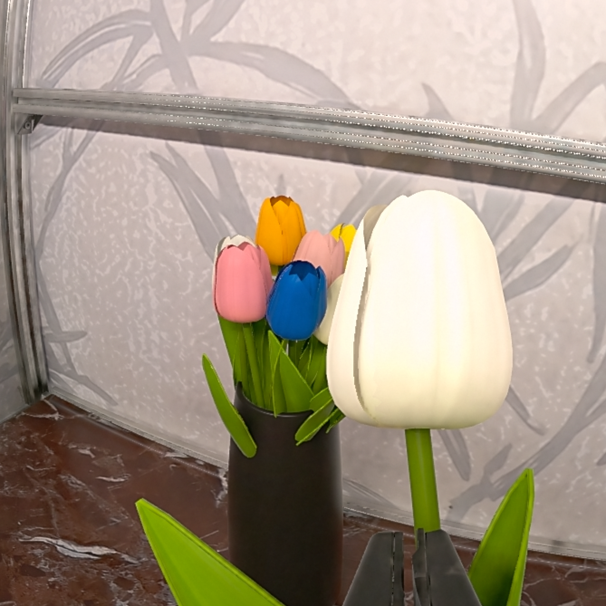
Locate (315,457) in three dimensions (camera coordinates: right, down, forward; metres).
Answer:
(0.007, 0.104, 0.365)

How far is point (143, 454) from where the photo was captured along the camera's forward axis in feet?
2.049

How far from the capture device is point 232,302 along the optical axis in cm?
30.9

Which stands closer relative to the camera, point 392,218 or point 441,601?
point 441,601

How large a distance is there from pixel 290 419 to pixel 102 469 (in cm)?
34.4

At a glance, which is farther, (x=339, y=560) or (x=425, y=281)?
(x=339, y=560)

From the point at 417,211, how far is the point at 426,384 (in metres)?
0.030

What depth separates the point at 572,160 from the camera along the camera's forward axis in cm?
37.9

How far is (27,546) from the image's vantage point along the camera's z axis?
46.7 cm

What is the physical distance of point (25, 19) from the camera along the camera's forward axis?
0.579 m

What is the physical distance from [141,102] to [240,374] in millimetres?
300

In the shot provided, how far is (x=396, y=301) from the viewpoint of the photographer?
9.0cm

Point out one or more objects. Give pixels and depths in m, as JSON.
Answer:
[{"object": "blue tulip", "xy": [291, 305], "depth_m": 0.297}, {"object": "pink tulip", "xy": [237, 264], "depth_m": 0.304}, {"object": "white tulip", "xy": [386, 338], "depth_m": 0.088}]

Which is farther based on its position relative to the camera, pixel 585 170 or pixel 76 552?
pixel 76 552

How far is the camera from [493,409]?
0.089 meters

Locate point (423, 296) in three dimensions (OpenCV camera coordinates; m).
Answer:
(0.019, -0.001, 0.087)

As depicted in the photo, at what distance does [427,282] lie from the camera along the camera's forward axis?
0.088 metres

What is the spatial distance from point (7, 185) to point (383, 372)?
694 millimetres
